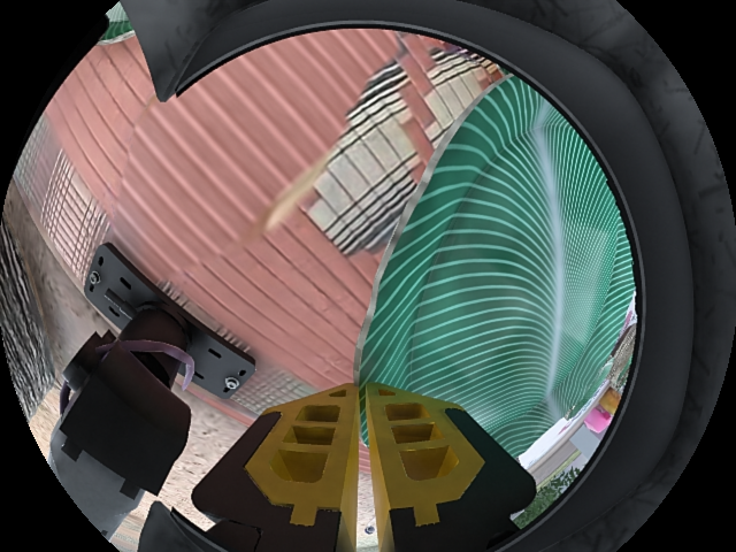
- Depth of the spot at pixel (623, 363) from the viewer?
- 689 mm
- Is the spot at pixel (441, 21) farther from the camera than the spot at pixel (216, 366), or is it the other way around?
- the spot at pixel (216, 366)
- Which is nearer to the camera, would you say: the spot at pixel (575, 378) or the spot at pixel (377, 277)?
- the spot at pixel (377, 277)
- How far does the spot at pixel (534, 432) lie from the point of view of this shot?
- 194 mm
- Find the depth of the spot at pixel (516, 148).
- 101 mm
